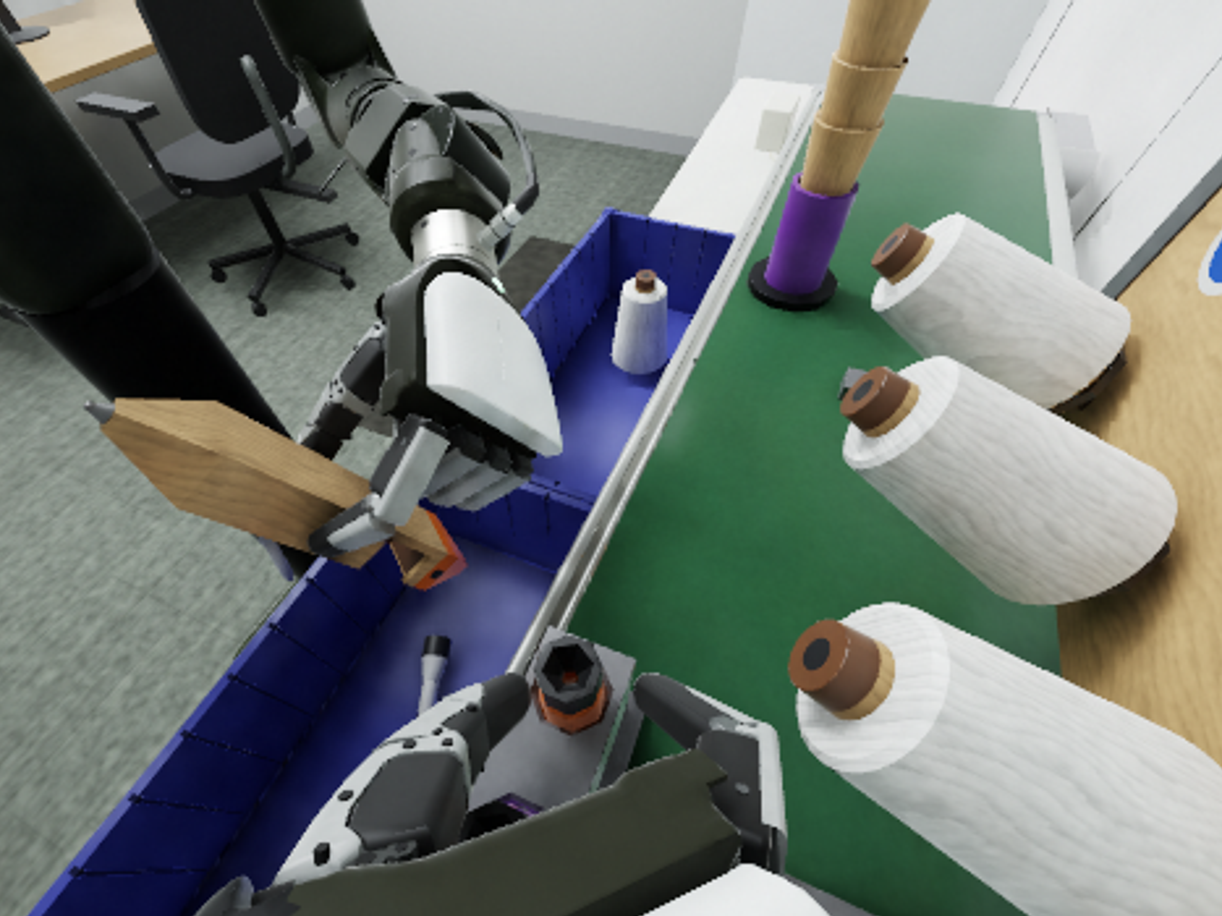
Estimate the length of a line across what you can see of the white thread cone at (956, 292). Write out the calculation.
True size ~ 12.9 cm
Edges: (877, 248), (1099, 374)
Size in the image = sqrt((1099 - 877)**2 + (374 - 248)**2) = 255 px
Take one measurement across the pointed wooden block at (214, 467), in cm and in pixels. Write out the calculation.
True size ~ 5.2 cm
Edges: (186, 511), (248, 417)
Size in the image = sqrt((248 - 186)**2 + (511 - 417)**2) = 113 px
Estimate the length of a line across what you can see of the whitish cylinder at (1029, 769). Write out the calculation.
True size ~ 6.4 cm
Edges: (976, 876), (1072, 684)
Size in the image = sqrt((1072 - 976)**2 + (876 - 684)**2) = 215 px
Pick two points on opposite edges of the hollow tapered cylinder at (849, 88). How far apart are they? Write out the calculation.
True size ~ 4.4 cm
Edges: (827, 84), (889, 96)
Size in the image = sqrt((889 - 827)**2 + (96 - 84)**2) = 63 px
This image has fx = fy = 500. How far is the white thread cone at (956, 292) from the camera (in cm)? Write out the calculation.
Depth = focal length * true size / size in the image = 500 * 12.9 / 255 = 25.3 cm
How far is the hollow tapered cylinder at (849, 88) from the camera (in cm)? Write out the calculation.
Depth = focal length * true size / size in the image = 500 * 4.4 / 63 = 34.9 cm
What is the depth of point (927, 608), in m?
0.32
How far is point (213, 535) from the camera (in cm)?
149.5
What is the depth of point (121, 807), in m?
0.32
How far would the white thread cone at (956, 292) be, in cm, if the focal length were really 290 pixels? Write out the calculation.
Depth = focal length * true size / size in the image = 290 * 12.9 / 255 = 14.7 cm
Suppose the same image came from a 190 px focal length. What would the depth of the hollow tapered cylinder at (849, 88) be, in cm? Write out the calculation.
Depth = focal length * true size / size in the image = 190 * 4.4 / 63 = 13.3 cm
